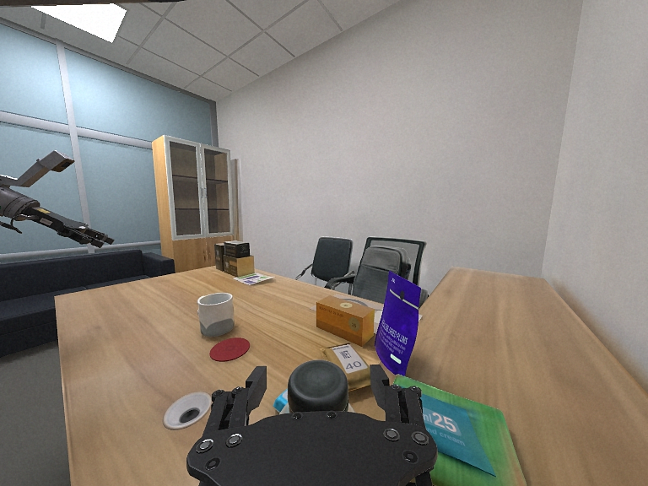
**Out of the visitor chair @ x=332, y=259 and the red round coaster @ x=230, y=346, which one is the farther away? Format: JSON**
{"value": "visitor chair"}

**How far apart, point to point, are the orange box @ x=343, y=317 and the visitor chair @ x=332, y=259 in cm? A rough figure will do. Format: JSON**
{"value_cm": 146}

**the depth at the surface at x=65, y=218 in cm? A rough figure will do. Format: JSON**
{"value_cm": 54}

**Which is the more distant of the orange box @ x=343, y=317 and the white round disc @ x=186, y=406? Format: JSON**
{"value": "orange box"}

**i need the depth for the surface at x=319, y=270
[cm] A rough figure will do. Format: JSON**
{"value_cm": 209}

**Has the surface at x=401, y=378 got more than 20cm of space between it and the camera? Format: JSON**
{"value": true}

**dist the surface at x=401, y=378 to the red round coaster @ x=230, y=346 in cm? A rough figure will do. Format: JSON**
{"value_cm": 41}

